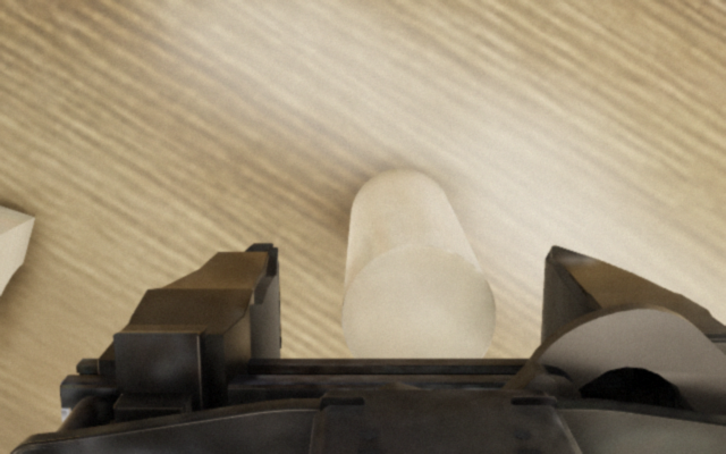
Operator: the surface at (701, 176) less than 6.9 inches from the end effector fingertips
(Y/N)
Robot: Y
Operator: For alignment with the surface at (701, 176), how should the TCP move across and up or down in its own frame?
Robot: right 3.6 inches, up 0.5 inches
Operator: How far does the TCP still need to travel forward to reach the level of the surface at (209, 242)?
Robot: 3.5 inches
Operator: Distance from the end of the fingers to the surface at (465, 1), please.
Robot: 4.3 inches
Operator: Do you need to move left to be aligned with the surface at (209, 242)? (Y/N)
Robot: Y
